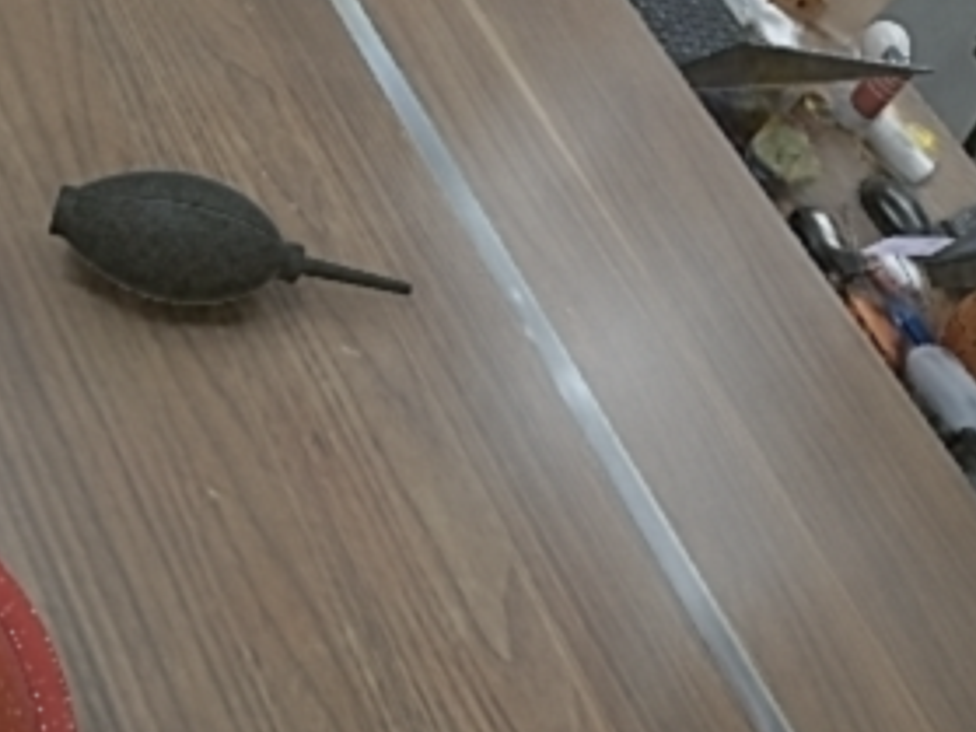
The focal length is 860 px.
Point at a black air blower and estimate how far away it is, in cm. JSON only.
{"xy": [208, 232], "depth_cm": 33.5}
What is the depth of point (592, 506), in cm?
41.8
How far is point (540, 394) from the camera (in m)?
0.441
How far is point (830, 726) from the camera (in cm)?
41.7
